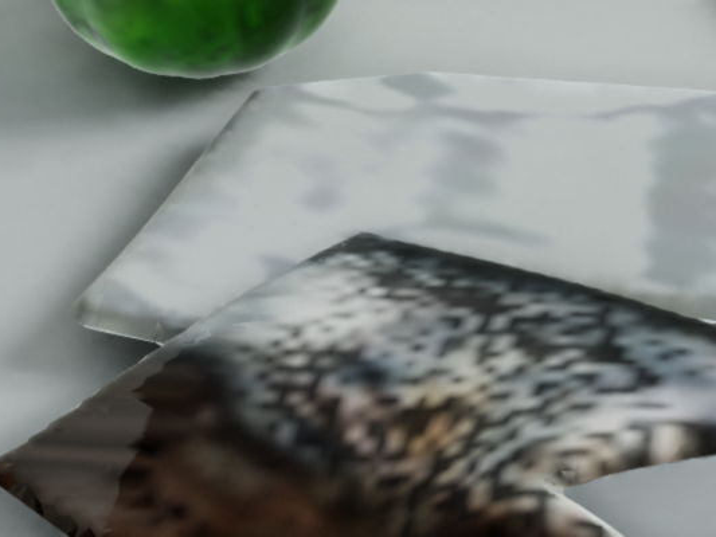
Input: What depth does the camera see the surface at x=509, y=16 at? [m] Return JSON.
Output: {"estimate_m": 0.410}
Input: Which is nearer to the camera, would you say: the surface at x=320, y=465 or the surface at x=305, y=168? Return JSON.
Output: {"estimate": "surface at x=320, y=465"}
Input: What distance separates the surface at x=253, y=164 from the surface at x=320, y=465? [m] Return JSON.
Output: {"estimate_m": 0.088}
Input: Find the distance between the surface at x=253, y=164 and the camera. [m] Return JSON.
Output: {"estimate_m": 0.345}
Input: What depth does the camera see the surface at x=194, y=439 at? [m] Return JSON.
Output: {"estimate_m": 0.275}
